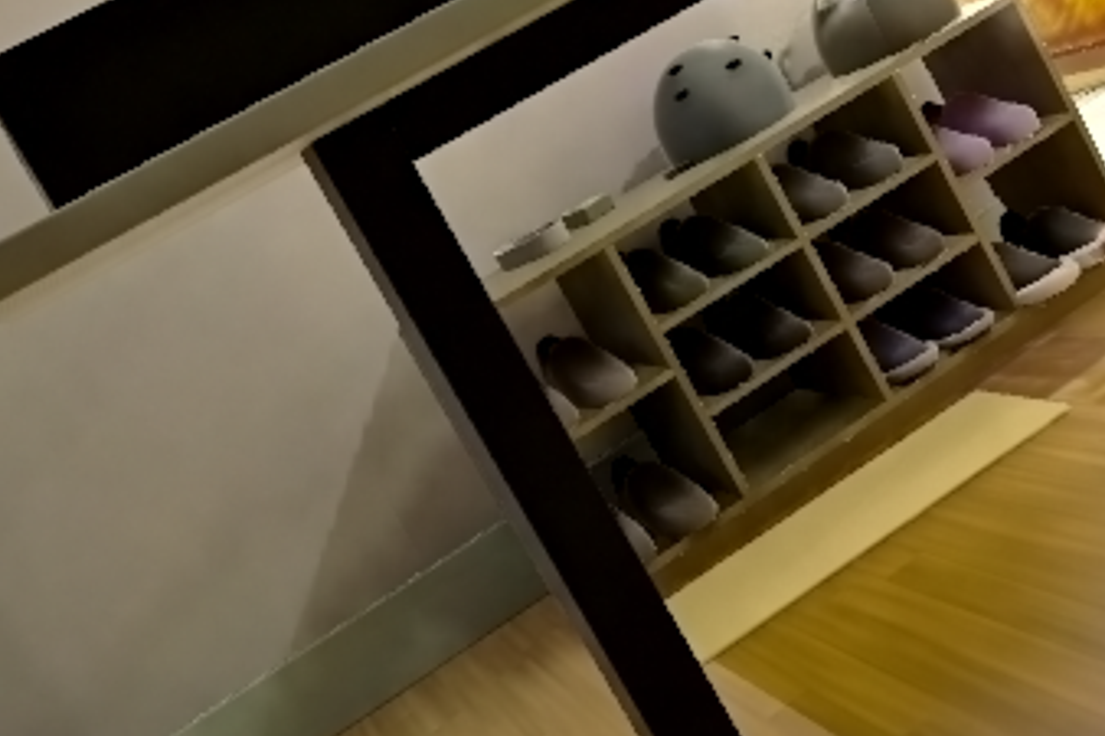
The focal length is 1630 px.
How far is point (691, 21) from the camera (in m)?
2.625
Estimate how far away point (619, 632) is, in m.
0.997
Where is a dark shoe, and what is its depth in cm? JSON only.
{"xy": [720, 253], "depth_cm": 230.4}
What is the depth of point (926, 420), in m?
2.331
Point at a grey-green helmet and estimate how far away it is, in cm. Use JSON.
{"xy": [730, 80], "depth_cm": 237.8}
